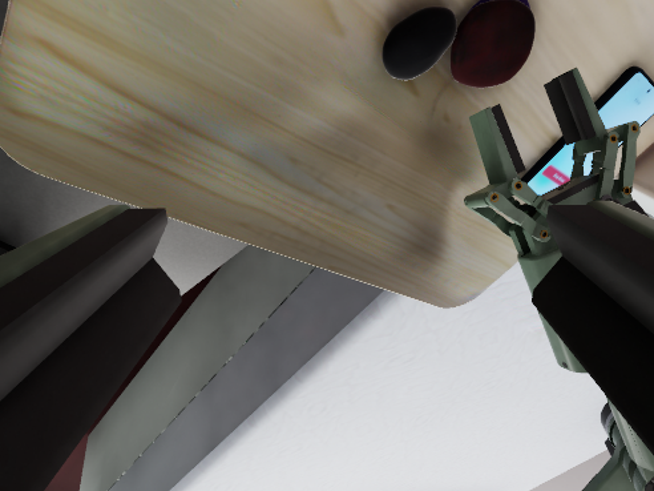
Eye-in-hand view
further back: the surface at x=344, y=282 or the surface at x=545, y=401: The surface at x=545, y=401.
the surface at x=89, y=318 camera range: 68 mm.
measured depth of the surface at x=360, y=298: 839 mm.
far object the surface at x=213, y=449 vs the surface at x=221, y=168: The surface at x=213, y=449.
distance between the surface at x=344, y=282 and the surface at x=360, y=298: 68 mm.
distance between the surface at x=89, y=318 and the surface at x=545, y=401: 1533 mm.
the surface at x=221, y=168 → the surface at x=213, y=449 length: 913 mm.
the surface at x=315, y=429 camera range: 1065 mm.
